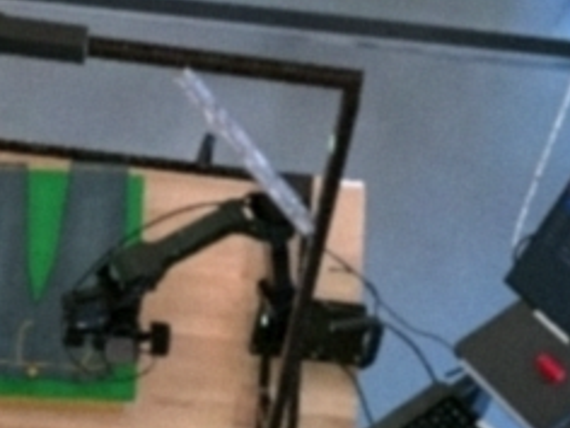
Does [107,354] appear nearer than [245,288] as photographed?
Yes

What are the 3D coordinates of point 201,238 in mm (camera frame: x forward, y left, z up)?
(2488, 134, -39)

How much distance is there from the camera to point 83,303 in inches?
97.75

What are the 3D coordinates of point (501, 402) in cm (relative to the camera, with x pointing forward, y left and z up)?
(271.2, -37.6, -32.8)

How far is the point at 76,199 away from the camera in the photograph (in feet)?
9.571

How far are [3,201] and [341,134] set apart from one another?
1.172 m

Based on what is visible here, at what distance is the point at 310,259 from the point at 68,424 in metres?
0.829

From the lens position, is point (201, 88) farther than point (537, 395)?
No

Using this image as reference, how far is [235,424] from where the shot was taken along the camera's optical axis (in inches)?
109.27

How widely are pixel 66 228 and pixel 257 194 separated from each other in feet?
1.555

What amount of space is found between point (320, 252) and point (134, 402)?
82.5 cm

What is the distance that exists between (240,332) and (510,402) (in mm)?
525

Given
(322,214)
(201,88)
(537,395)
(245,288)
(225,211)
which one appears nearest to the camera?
(201,88)

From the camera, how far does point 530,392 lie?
8.912ft

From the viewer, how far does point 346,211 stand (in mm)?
3109

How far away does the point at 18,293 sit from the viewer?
109.02 inches

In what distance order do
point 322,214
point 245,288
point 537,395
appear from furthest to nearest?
point 245,288 → point 537,395 → point 322,214

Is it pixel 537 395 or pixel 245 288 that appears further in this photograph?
pixel 245 288

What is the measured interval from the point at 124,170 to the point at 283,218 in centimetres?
54.0

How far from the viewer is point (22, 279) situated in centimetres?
279.0

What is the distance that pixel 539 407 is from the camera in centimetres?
270.0

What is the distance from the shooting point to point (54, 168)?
3084 mm

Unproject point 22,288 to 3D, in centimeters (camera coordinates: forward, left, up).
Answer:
(277.7, 47.0, -13.4)
